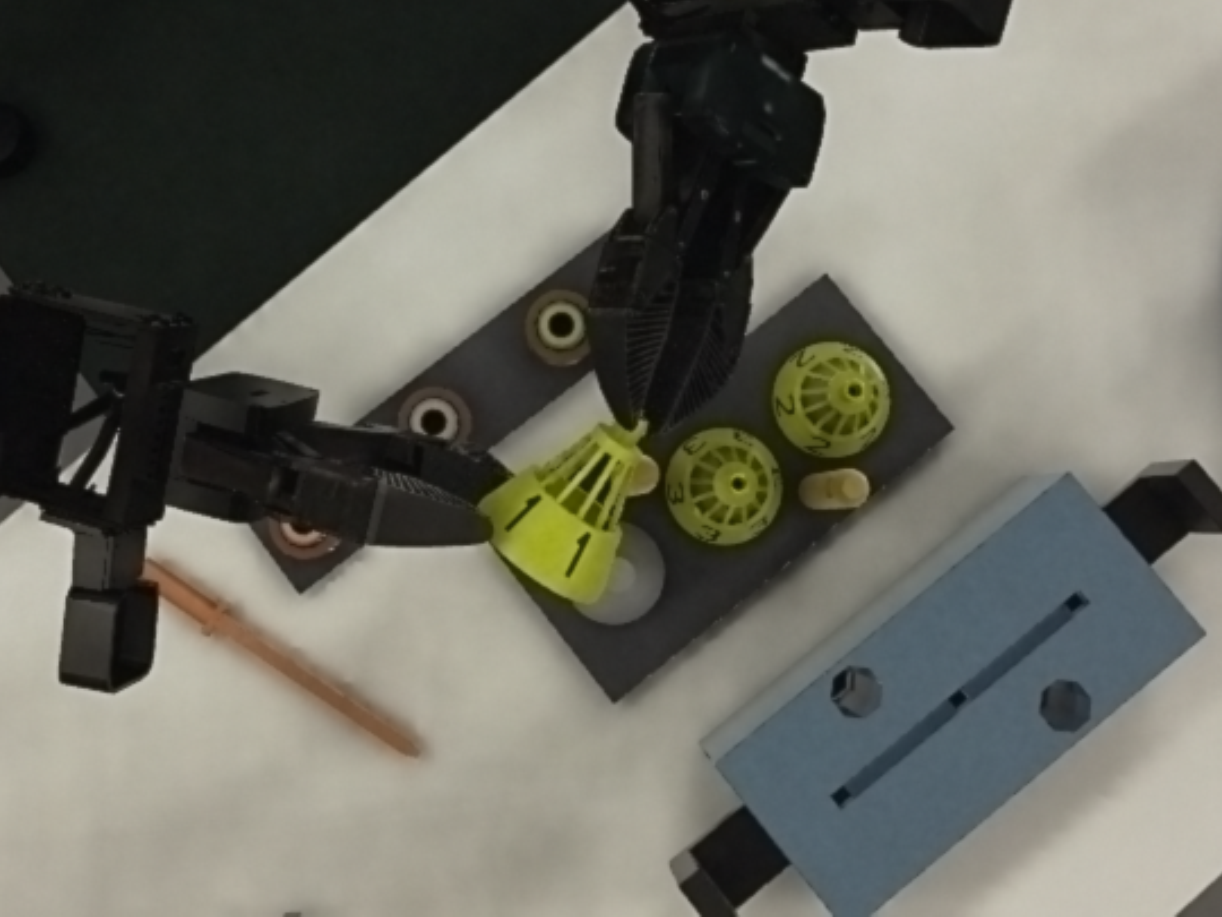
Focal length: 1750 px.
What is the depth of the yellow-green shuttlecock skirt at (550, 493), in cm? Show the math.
True size ~ 5.1 cm
Edges: (506, 482), (621, 511)
Size in pixels = sqrt((621 - 506)**2 + (511 - 482)**2) = 119 px
Distance from the camera = focal length * true size / size in pixels = 1750 * 5.1 / 119 = 75.0 cm
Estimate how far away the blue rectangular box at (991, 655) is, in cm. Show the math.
True size ~ 34.9 cm
Edges: (692, 905), (1208, 475)
Size in pixels = sqrt((1208 - 692)**2 + (905 - 475)**2) = 672 px
Distance from the camera = focal length * true size / size in pixels = 1750 * 34.9 / 672 = 90.9 cm
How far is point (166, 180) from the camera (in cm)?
153.9
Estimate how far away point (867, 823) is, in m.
0.906
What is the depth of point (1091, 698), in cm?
91.1
